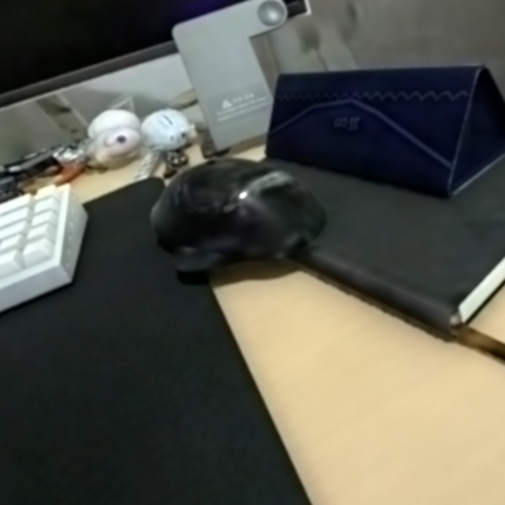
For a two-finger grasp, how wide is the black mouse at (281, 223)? The black mouse at (281, 223): about 2.4 in.
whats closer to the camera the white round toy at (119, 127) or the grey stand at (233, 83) The grey stand is closest.
